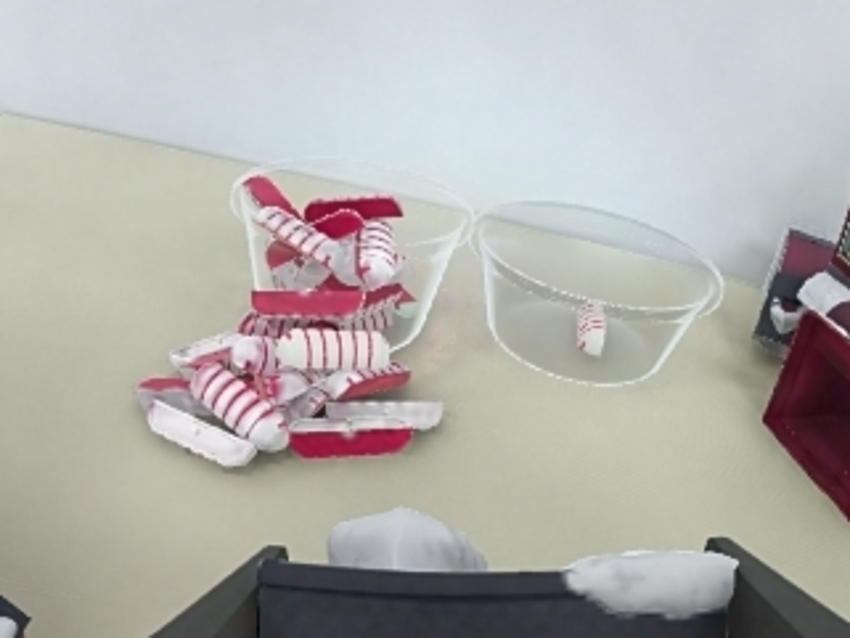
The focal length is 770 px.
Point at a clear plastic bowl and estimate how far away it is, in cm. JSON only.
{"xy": [620, 319], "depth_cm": 35.9}
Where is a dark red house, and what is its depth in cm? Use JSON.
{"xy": [832, 435], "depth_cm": 37.9}
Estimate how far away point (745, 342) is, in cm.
47.9
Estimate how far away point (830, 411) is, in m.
0.397
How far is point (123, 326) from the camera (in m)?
0.376
